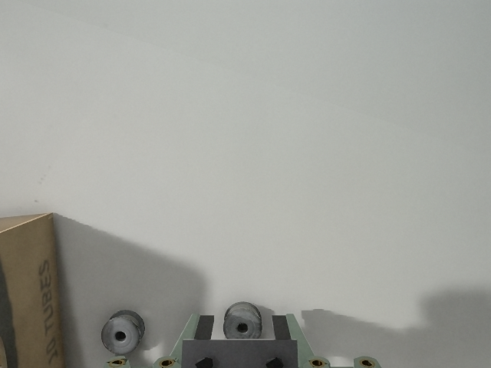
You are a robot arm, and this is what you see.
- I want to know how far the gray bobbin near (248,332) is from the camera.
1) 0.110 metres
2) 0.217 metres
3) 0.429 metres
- 2
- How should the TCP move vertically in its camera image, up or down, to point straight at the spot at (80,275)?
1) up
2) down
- 1
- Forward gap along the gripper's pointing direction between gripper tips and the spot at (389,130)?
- 0.022 metres.
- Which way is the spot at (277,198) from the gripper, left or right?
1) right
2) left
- 1
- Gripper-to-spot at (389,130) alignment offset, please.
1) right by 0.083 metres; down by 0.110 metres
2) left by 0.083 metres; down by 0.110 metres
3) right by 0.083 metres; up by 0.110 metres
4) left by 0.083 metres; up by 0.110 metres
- 3
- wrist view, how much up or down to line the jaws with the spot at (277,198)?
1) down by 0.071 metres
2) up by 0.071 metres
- 2
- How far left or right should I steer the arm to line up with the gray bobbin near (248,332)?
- Right by 0.003 metres.
